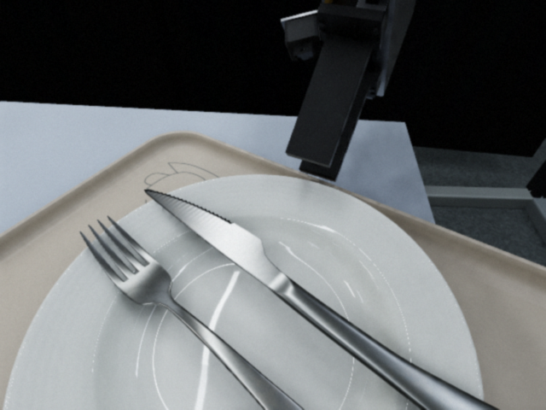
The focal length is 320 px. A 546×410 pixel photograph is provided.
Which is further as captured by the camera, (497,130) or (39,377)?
(497,130)

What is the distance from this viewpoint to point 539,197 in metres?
1.11

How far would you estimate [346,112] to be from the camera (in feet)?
0.63

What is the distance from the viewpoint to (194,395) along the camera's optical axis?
0.506ft

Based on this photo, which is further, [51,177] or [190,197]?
[51,177]

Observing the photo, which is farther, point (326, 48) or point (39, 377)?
point (326, 48)

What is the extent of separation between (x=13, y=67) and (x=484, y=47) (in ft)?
4.95

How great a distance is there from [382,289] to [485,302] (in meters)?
0.08

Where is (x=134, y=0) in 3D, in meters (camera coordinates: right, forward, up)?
(-0.390, 0.898, 0.575)

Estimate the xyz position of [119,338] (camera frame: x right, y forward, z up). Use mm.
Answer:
(-79, 165, -69)

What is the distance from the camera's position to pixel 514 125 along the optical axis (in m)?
1.11

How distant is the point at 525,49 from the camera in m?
0.95

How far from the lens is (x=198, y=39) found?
96.0 centimetres

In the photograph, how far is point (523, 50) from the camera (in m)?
0.96

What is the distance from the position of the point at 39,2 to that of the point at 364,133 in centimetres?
109.4

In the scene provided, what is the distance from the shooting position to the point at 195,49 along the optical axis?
977mm

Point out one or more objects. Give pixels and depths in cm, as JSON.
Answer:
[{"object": "silver fork", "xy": [270, 396], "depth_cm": 12.8}, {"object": "silver steak knife", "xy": [217, 229], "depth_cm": 18.9}]

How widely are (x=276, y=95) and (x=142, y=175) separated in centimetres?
92.1
